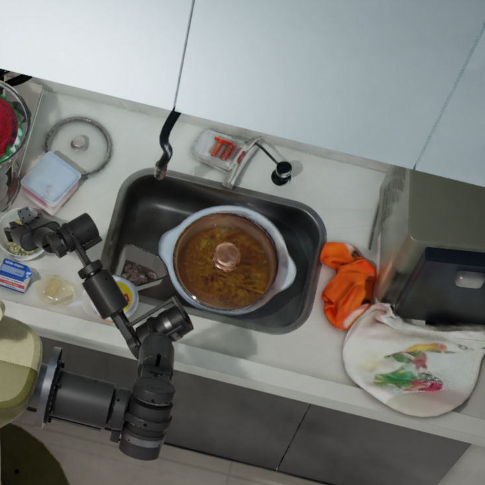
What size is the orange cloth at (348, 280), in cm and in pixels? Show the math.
Actual size ≈ 20.6 cm
Edges: (347, 243), (350, 327)
Size in pixels = √((350 - 347)² + (327 - 243)²) = 84 px
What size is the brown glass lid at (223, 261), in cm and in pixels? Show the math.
Actual size ≈ 25.3 cm
Edges: (172, 261), (277, 261)
Size in pixels = 277 - 172 = 105 px
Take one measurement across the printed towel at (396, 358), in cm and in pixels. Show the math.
Actual size ≈ 31.9 cm
Edges: (344, 342), (475, 382)
Size in pixels = √((475 - 344)² + (382 - 342)²) = 137 px
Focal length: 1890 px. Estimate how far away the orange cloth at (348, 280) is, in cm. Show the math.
Distance from the camera = focal length × actual size / size in pixels = 1890 × 20.6 / 84 = 463.5 cm
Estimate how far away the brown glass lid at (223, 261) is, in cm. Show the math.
Distance from the camera = focal length × actual size / size in pixels = 1890 × 25.3 / 105 = 455.4 cm
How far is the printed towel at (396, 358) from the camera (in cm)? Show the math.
Distance from the camera = focal length × actual size / size in pixels = 1890 × 31.9 / 137 = 440.1 cm
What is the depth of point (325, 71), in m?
3.428
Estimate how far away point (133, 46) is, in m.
3.514
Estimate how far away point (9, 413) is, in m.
3.703
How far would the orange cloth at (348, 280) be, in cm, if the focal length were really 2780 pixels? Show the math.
Distance from the camera = focal length × actual size / size in pixels = 2780 × 20.6 / 84 = 681.8 cm
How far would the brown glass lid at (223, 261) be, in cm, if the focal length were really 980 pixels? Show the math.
Distance from the camera = focal length × actual size / size in pixels = 980 × 25.3 / 105 = 236.1 cm
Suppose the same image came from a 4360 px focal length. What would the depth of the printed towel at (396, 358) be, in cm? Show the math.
Distance from the camera = focal length × actual size / size in pixels = 4360 × 31.9 / 137 = 1015.2 cm
